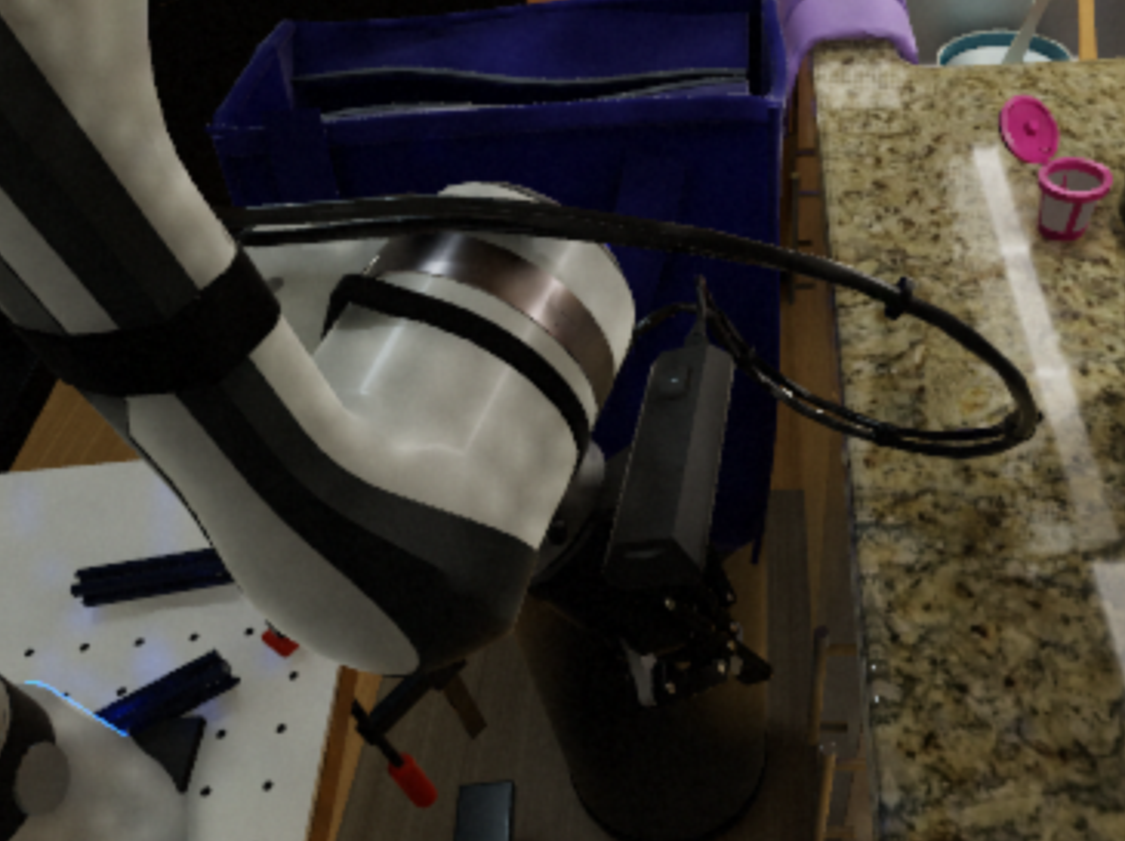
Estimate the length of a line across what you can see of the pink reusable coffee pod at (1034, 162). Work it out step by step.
Actual size ≈ 9.5 cm
Edges: (999, 126), (1090, 218)
Size in the image = √((1090 - 999)² + (218 - 126)²) = 129 px
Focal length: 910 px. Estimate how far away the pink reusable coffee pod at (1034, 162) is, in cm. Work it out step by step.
Distance = focal length · actual size / size in the image = 910 · 9.5 / 129 = 67.0 cm
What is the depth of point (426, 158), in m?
0.538
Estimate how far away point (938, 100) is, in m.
0.824
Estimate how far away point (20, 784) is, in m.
0.417
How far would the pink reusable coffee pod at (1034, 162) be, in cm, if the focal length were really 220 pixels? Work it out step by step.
Distance = focal length · actual size / size in the image = 220 · 9.5 / 129 = 16.2 cm
